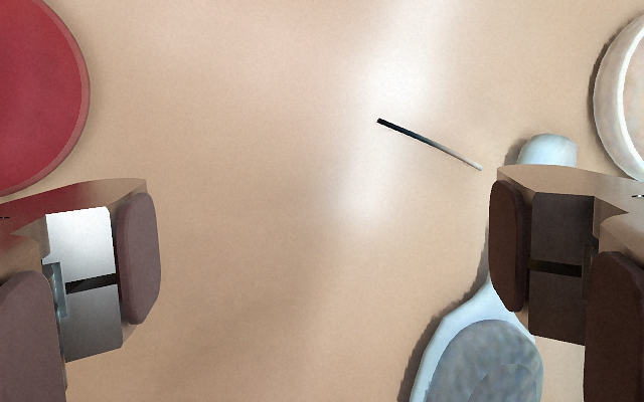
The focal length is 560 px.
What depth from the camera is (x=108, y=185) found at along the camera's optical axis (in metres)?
0.152

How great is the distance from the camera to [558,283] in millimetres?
122

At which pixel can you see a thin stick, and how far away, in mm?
[439, 147], 269 mm

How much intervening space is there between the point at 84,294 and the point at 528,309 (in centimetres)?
9.8

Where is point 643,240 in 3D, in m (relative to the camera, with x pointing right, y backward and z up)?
(0.044, -0.077, -0.005)

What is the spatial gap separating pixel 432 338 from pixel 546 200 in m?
0.167

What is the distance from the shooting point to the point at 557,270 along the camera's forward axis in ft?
0.406

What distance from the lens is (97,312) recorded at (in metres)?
0.124

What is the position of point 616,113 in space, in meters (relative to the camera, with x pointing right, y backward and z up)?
(0.138, -0.265, 0.041)

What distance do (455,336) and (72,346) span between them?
19.1 cm

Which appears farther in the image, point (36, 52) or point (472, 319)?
point (472, 319)

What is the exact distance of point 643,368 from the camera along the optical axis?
0.068 meters

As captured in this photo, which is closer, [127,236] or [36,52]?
[127,236]

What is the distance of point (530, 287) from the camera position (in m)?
0.125

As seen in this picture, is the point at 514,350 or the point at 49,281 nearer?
the point at 49,281

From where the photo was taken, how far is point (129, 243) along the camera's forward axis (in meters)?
0.128

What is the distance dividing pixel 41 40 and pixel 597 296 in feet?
0.752

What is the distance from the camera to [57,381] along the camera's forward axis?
88mm
